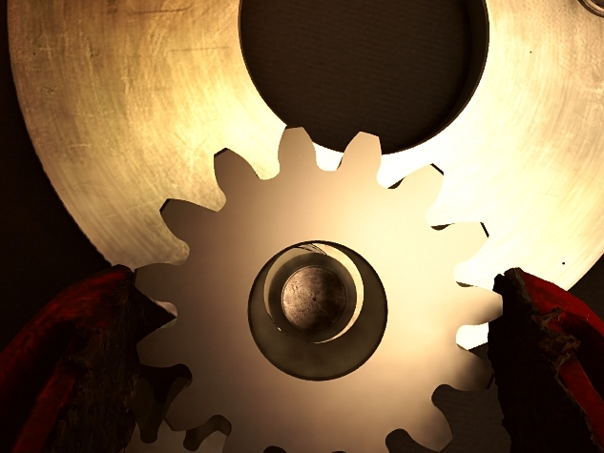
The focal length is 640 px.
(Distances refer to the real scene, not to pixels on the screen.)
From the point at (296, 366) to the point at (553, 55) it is 9.5 cm.
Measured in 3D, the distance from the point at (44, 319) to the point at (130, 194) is 5.7 cm.
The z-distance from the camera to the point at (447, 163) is 13.1 cm.
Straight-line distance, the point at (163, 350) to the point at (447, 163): 7.9 cm.
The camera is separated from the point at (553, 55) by 13.4 cm.
